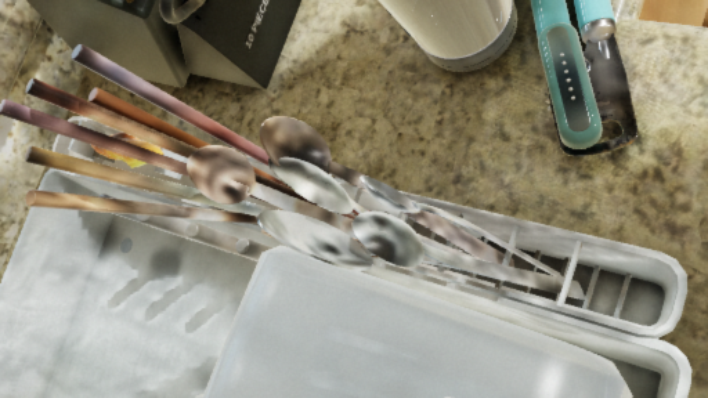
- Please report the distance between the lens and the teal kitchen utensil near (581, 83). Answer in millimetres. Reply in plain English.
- The teal kitchen utensil near (581, 83) sits about 423 mm away.
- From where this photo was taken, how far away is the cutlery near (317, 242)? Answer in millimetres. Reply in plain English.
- 295 mm.
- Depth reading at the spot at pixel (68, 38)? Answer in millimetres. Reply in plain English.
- 587 mm from the camera.
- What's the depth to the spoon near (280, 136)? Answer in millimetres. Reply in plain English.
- 301 mm.
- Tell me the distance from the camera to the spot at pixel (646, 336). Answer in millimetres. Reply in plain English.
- The depth is 327 mm.
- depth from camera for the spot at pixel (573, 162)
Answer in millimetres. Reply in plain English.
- Looks like 459 mm.
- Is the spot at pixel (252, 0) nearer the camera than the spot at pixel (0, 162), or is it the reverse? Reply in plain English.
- Looks like the spot at pixel (252, 0).
